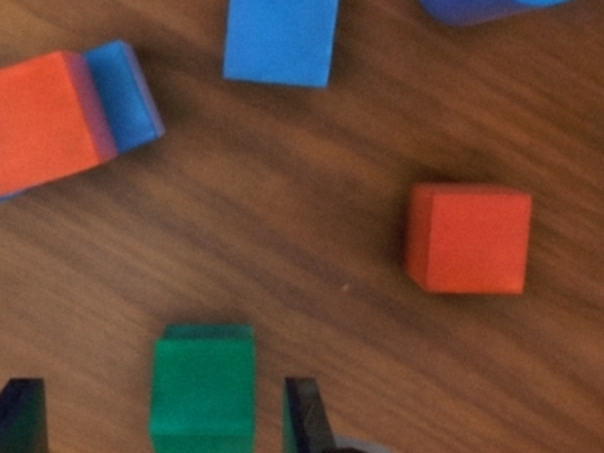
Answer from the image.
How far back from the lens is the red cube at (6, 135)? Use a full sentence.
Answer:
Looking through the camera, the red cube at (6, 135) is about 17.1cm away.
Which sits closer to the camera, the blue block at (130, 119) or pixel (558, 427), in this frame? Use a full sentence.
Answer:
Looking at the blue block at (130, 119) and pixel (558, 427), what sits nearer the lens is the blue block at (130, 119).
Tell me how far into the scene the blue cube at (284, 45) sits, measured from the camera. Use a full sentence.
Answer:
The z-distance from the camera to the blue cube at (284, 45) is 20.4cm.
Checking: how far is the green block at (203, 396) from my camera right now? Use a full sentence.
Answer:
The estimated depth of the green block at (203, 396) from the camera is 20.6cm.
